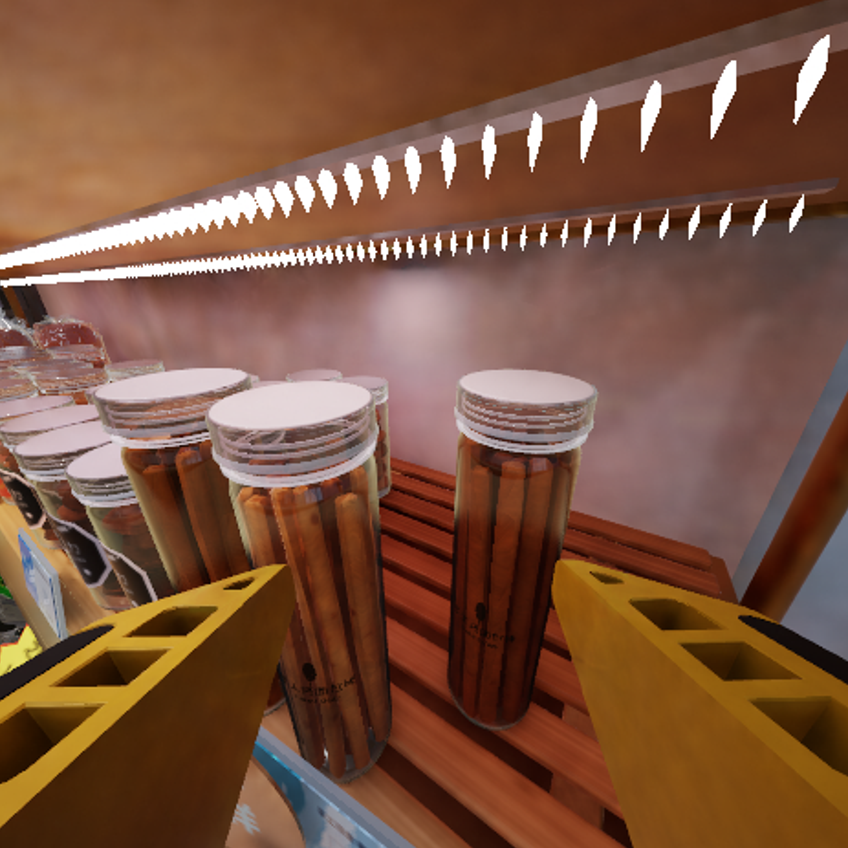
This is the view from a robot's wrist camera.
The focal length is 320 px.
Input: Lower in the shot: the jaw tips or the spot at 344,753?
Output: The spot at 344,753 is lower in the shot.
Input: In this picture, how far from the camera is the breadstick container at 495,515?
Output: It's 5.2 inches away.
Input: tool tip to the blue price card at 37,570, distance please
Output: The blue price card at 37,570 is 13.9 inches away.
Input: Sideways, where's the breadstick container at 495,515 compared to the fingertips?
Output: About 1.2 inches to the right, I think.
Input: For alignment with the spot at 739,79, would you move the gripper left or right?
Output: The answer is right.
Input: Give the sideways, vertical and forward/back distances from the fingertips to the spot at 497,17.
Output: 0.7 inches to the right, 5.1 inches up and 1.3 inches forward.
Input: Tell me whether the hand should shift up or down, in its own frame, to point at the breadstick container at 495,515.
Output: Move the gripper down.
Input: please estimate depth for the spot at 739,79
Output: 3.6 inches.
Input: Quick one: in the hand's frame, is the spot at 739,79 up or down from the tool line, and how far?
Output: Looks like 5.1 inches up.
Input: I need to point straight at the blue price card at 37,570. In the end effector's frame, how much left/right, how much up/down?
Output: You'd move 11.9 inches to the left and 5.1 inches down.
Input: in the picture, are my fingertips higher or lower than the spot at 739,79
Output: In the picture, the fingertips appear lower than the spot at 739,79.
